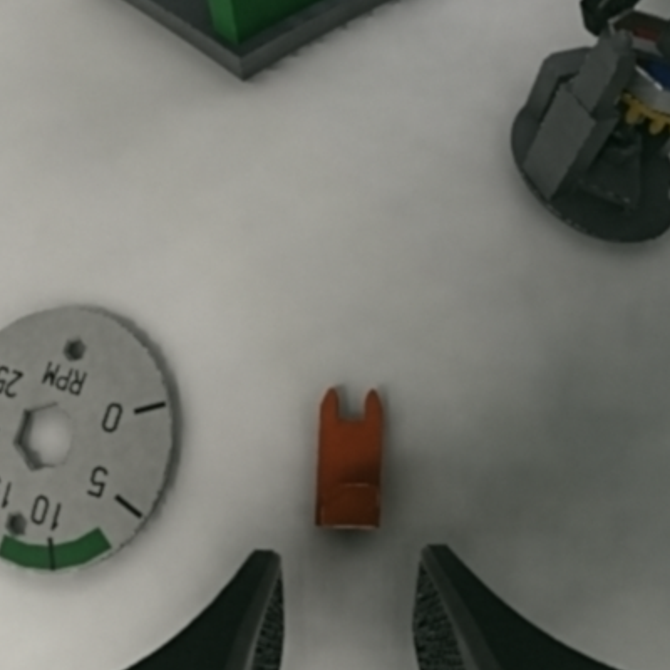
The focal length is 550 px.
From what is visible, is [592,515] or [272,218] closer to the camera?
[592,515]

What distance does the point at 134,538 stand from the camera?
5.15 inches

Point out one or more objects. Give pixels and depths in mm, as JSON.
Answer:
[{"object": "dial", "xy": [129, 391], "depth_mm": 141}, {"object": "orange pronged clip", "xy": [352, 456], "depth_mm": 135}]

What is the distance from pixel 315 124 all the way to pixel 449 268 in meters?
0.067

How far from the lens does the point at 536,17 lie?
20.3 centimetres

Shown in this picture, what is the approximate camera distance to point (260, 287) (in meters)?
0.155

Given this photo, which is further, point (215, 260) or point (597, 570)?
point (215, 260)

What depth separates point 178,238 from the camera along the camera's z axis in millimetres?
161

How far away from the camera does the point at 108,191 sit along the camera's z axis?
16.8cm

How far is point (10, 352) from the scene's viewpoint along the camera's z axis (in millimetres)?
144

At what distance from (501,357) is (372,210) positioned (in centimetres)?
5.8

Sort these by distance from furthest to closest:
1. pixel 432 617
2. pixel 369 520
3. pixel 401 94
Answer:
pixel 401 94 > pixel 369 520 > pixel 432 617

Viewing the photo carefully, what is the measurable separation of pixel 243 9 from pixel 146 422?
135 millimetres

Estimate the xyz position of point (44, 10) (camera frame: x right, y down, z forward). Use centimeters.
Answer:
(-13.6, -15.7, 20.8)

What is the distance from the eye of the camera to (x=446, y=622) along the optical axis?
8.2 centimetres

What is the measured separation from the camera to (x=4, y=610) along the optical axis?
0.122 metres

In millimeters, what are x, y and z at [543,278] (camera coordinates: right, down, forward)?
(62, -18, 158)

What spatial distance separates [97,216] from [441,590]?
0.147 m
